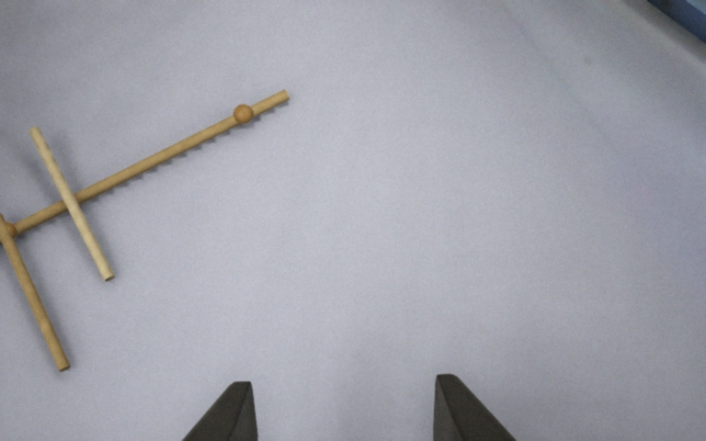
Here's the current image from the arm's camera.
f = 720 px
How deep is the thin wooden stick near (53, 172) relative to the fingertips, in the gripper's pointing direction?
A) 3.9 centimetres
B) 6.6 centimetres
B)

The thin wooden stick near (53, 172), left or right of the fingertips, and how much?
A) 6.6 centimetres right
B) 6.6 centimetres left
B)

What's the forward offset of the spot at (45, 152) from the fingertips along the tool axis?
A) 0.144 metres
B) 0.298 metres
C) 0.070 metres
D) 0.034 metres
C)

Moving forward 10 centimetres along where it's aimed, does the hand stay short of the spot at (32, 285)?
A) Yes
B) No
B)

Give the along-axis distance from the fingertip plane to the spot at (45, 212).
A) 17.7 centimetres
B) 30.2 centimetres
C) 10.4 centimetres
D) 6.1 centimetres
D)

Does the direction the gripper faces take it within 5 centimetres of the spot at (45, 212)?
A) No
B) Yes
A)

